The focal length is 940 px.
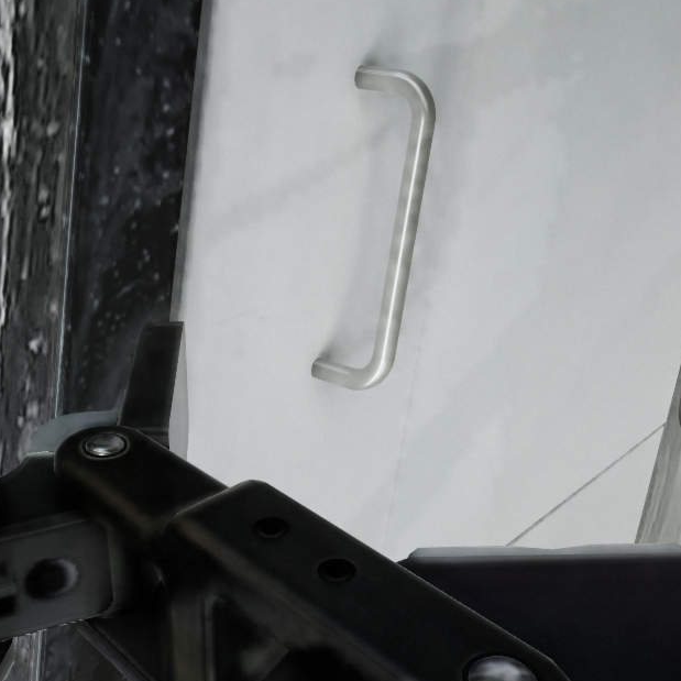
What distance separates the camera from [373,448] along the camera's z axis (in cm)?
39.3

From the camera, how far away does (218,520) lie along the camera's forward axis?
91 mm

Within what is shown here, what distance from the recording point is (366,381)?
32.2cm

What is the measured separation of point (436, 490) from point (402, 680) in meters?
0.40

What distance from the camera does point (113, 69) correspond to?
212 millimetres

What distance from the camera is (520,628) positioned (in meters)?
0.09

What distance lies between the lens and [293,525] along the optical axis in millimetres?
91

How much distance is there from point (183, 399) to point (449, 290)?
0.28m

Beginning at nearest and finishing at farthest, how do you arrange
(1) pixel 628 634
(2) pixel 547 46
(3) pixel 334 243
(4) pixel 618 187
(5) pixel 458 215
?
1. (1) pixel 628 634
2. (3) pixel 334 243
3. (5) pixel 458 215
4. (2) pixel 547 46
5. (4) pixel 618 187

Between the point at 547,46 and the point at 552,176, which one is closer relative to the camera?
the point at 547,46

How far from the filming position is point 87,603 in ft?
0.37

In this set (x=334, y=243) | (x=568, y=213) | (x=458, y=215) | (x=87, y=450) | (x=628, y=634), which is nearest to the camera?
(x=628, y=634)

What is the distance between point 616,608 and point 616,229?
1.789 feet

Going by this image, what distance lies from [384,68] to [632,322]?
451mm

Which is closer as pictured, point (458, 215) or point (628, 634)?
point (628, 634)

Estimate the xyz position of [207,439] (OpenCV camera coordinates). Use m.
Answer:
(-0.042, 0.031, 0.292)

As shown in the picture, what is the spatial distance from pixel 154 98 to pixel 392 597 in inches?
6.78

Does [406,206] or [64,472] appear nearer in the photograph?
[64,472]

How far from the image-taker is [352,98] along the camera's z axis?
0.31m

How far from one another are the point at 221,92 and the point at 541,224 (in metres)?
0.28

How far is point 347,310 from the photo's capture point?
34.5 cm

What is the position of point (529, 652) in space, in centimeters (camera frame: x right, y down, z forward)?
(1.5, 2.5, 7.7)

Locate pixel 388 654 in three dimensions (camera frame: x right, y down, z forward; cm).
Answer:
(0.4, 2.5, 7.6)
